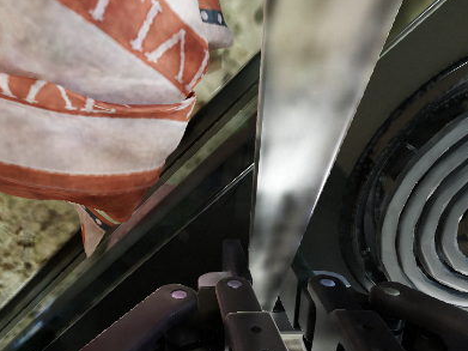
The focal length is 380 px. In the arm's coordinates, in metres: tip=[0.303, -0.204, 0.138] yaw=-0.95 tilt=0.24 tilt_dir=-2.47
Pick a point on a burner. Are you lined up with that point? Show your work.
Burner: at (421, 189)
Spot straight below the gripper: (240, 201)
Offset right in the image ≈ 0.089 m
Offset up in the image ≈ 0.015 m
Image right, in the arm's axes = (cos(yaw), sin(yaw)) = (cos(-0.95), sin(-0.95)) = (0.582, -0.813)
Image up, in the arm's axes = (-sin(yaw), cos(yaw)) = (0.813, 0.582)
Move = offset right × image right + offset up × image up = 0.089 × (0.582, -0.813) + 0.015 × (0.813, 0.582) = (0.064, -0.064) m
Goal = tip + move = (0.303, -0.204) + (0.064, -0.064) = (0.367, -0.268) m
Length of the move = √(0.064² + (-0.064)²) = 0.091 m
Lined up (within 0.02 m)? 0.091 ≥ 0.02, so no
